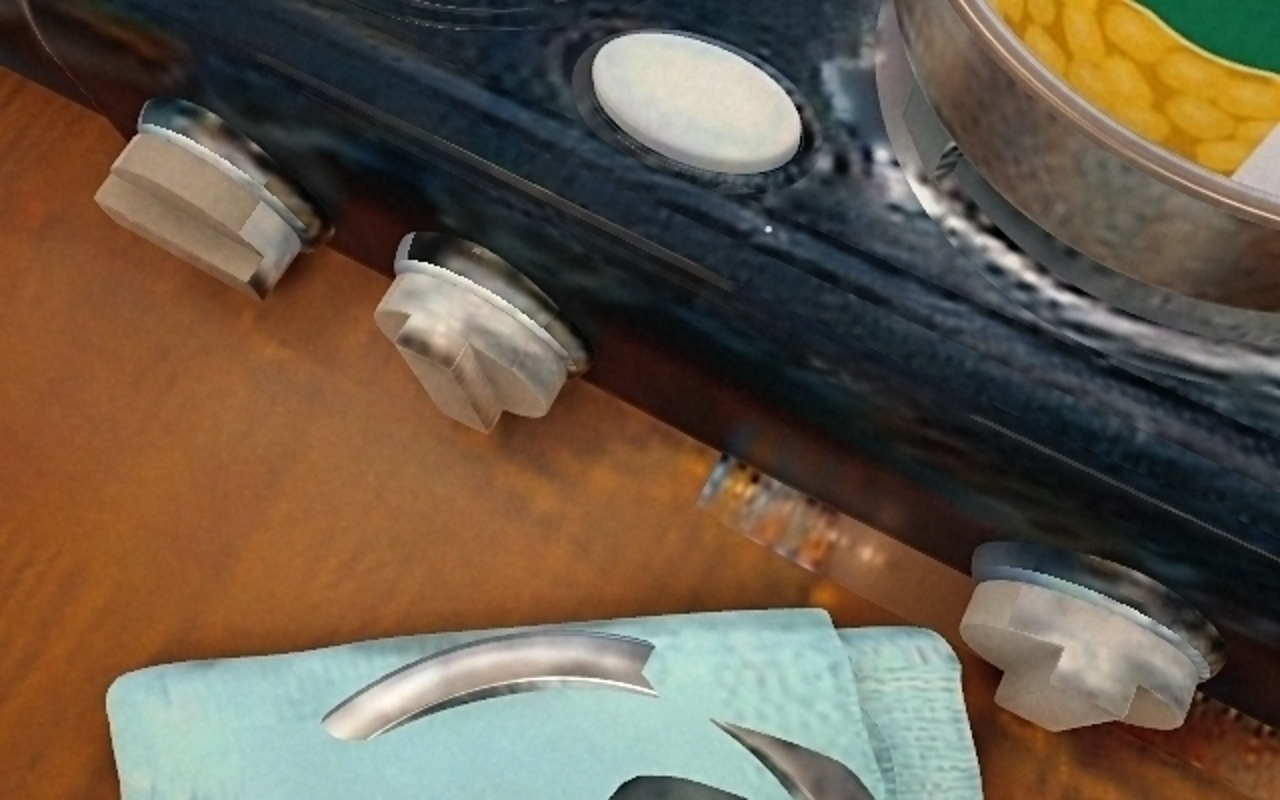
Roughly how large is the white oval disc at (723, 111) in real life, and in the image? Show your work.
True size ~ 2.9 cm
Edge pixels: (592, 68), (799, 137)
Size in pixels = sqrt((799 - 592)**2 + (137 - 68)**2) = 218 px
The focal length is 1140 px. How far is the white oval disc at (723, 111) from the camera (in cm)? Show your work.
Depth = focal length * true size / size in pixels = 1140 * 2.9 / 218 = 15.2 cm
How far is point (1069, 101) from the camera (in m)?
0.104
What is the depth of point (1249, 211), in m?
0.100
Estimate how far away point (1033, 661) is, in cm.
14.9
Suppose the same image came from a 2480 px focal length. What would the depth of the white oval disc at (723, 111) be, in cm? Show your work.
Depth = focal length * true size / size in pixels = 2480 * 2.9 / 218 = 33.0 cm
